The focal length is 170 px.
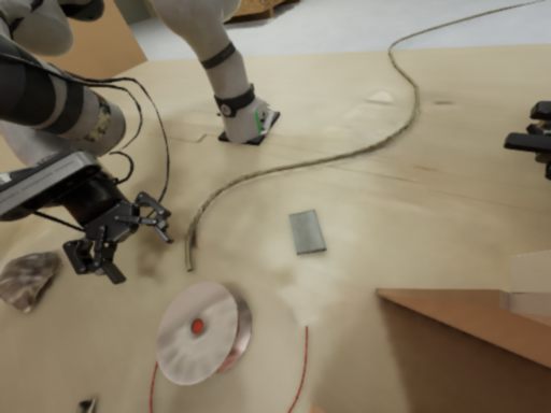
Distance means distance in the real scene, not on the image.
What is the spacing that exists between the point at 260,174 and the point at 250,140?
173 mm

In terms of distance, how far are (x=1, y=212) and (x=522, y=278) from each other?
0.47 metres

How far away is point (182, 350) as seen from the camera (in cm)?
22.8

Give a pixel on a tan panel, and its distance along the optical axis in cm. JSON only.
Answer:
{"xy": [533, 311], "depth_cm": 7.7}

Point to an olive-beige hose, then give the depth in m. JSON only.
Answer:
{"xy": [188, 253], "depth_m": 0.385}

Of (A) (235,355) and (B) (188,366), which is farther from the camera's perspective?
(A) (235,355)

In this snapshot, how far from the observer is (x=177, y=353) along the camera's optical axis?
0.23 metres

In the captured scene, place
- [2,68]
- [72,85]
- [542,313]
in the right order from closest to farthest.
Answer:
[542,313], [2,68], [72,85]

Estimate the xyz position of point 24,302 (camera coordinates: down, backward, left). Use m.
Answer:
(0.201, -0.364, 0.525)

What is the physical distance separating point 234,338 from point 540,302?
10.31 inches

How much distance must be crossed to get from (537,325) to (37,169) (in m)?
0.48

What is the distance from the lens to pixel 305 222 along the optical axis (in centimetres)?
39.2

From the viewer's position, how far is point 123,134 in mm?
349

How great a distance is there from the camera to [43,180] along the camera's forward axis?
0.742ft

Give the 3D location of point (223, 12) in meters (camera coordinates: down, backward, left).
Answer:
(-0.438, -0.393, 0.118)

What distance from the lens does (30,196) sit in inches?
8.68

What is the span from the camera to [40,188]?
0.735 ft

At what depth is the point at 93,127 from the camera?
0.30 meters

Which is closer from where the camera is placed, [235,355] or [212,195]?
[235,355]
